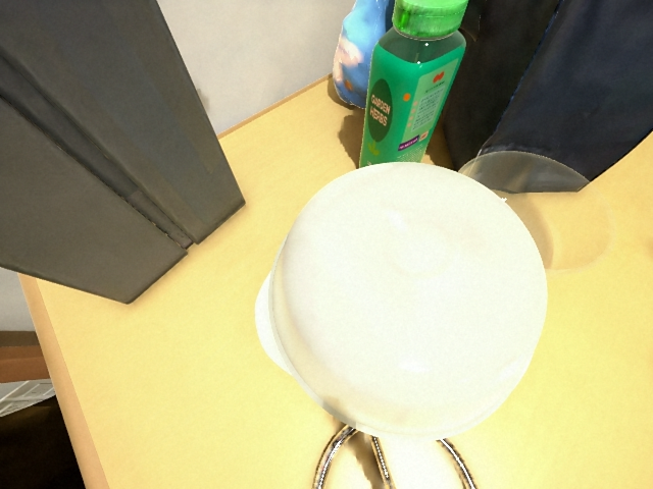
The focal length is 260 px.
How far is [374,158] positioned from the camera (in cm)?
33.0

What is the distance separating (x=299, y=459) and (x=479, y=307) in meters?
0.210

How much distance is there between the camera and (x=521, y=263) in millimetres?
153

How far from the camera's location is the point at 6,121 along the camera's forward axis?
0.491ft

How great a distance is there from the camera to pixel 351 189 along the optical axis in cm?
18.4

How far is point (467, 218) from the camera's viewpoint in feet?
0.543

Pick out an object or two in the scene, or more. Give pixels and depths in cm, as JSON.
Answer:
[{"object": "white lidded container", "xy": [260, 313], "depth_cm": 20.6}, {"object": "silver paper towel holder", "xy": [319, 475], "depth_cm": 21.7}, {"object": "white lidded dish", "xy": [445, 331], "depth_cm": 13.5}, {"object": "green bottle", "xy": [421, 87], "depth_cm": 23.9}]

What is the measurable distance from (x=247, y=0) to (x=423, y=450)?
571mm

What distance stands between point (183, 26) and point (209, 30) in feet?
0.114

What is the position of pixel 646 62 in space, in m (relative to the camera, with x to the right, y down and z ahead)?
(0.273, -0.155, 0.221)

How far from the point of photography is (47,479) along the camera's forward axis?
272mm

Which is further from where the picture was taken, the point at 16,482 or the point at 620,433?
the point at 16,482

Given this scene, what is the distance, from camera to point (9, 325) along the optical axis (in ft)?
1.393

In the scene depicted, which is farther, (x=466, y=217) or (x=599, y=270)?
(x=599, y=270)

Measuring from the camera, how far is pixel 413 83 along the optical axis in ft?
0.763

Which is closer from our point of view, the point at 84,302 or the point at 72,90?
the point at 72,90

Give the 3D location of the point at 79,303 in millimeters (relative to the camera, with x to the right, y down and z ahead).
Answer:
(-295, 70, 308)

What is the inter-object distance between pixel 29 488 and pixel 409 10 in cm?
56.5
